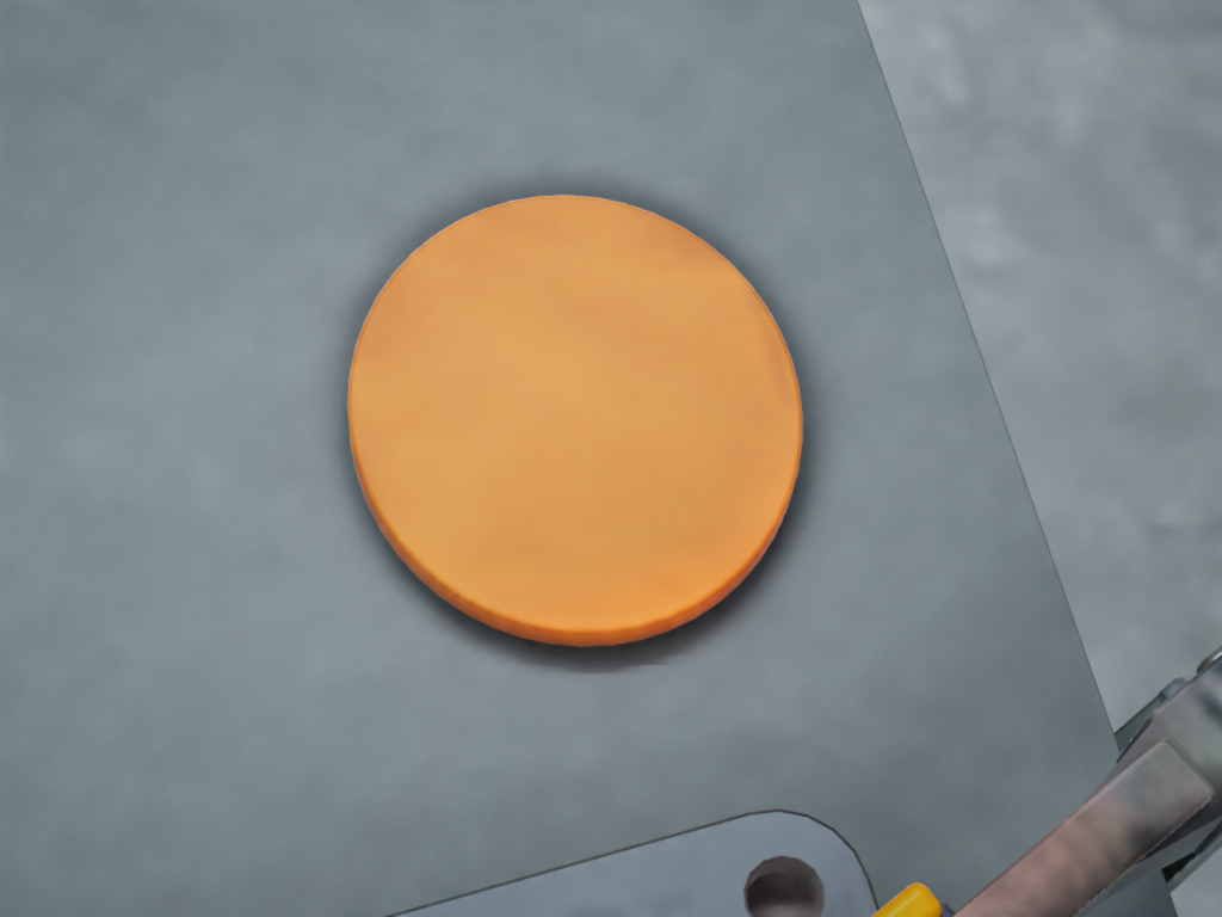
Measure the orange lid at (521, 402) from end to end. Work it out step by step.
True size ≈ 6.8 cm
Edges: (354, 347), (792, 493)
Apparent size = sqrt((792 - 354)^2 + (493 - 347)^2) = 462 px
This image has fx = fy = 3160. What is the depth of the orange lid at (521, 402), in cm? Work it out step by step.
Depth = focal length * true size / apparent size = 3160 * 6.8 / 462 = 46.5 cm
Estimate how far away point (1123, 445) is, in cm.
143.3
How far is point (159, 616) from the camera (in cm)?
46.1
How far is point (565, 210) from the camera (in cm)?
47.6
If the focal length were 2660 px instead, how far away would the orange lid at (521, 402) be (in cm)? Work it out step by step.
Depth = focal length * true size / apparent size = 2660 * 6.8 / 462 = 39.2 cm
